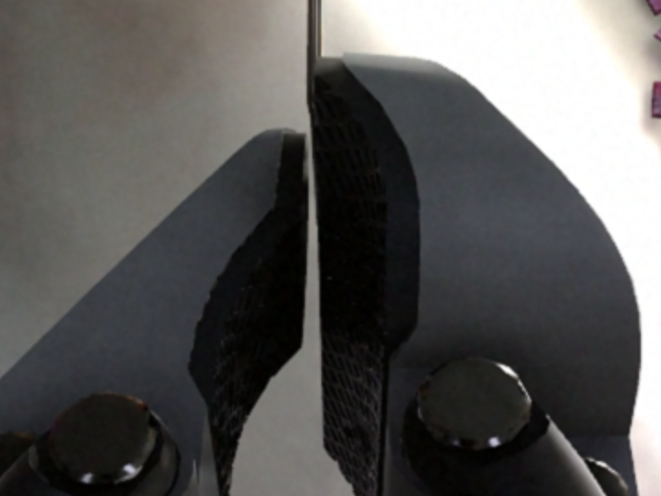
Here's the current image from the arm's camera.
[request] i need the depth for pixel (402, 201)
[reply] The camera is 8.5 cm from pixel (402, 201).
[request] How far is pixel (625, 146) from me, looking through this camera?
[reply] Roughly 46.4 cm from the viewpoint.
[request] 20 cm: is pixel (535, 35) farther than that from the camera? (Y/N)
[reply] Y
